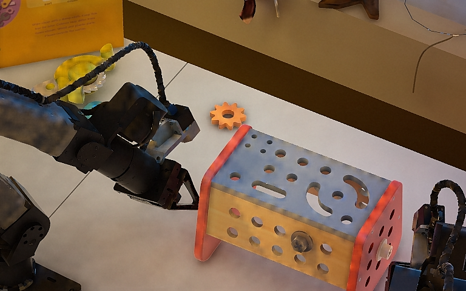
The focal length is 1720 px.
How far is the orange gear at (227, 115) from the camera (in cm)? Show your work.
Real span ≈ 5.6 cm
Endpoints: (209, 113), (245, 118)
Apparent span = √((245 − 209)² + (118 − 113)²) = 36 px
Depth = focal length × real span ÷ apparent span = 1720 × 5.6 ÷ 36 = 267.6 cm
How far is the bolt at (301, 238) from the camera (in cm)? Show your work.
Real span ≈ 2.9 cm
Endpoints: (301, 231), (301, 252)
Apparent span = 252 − 231 = 21 px
Depth = focal length × real span ÷ apparent span = 1720 × 2.9 ÷ 21 = 237.5 cm
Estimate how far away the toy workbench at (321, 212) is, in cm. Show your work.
Real span ≈ 29.4 cm
Endpoints: (200, 187), (402, 229)
Apparent span = √((402 − 200)² + (229 − 187)²) = 206 px
Depth = focal length × real span ÷ apparent span = 1720 × 29.4 ÷ 206 = 245.5 cm
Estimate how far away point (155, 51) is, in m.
2.777
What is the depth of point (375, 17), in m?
3.419
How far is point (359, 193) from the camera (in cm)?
240.3
